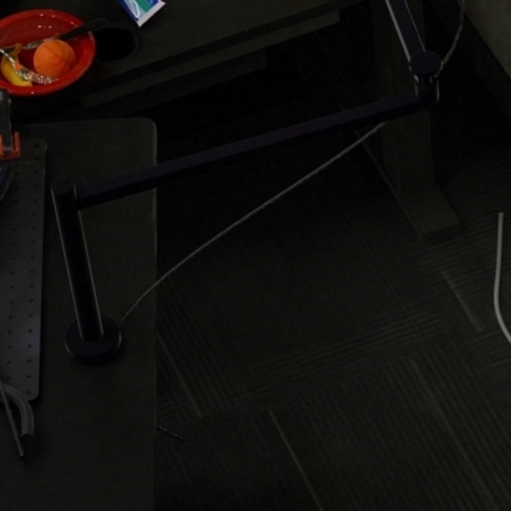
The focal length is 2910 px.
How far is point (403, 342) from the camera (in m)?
4.859
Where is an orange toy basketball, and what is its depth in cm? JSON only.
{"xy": [60, 59], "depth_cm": 420.9}
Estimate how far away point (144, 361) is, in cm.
364.7
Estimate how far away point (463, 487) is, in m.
4.651
